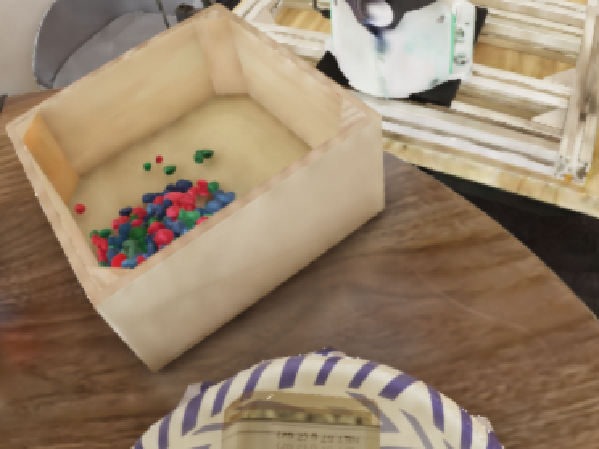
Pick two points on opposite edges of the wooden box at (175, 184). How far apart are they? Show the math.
Real span ≈ 13.2 cm
Edges: (67, 257), (332, 80)
Span in the image = sqrt((332 - 67)^2 + (257 - 80)^2) = 319 px
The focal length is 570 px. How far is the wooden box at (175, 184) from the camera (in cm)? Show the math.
Distance = focal length * real span / span in the image = 570 * 13.2 / 319 = 23.6 cm
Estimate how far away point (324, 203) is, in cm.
23.6
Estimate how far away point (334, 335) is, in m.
0.236
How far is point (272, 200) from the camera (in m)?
0.214
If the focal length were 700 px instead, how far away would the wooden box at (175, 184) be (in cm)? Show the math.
Distance = focal length * real span / span in the image = 700 * 13.2 / 319 = 29.0 cm
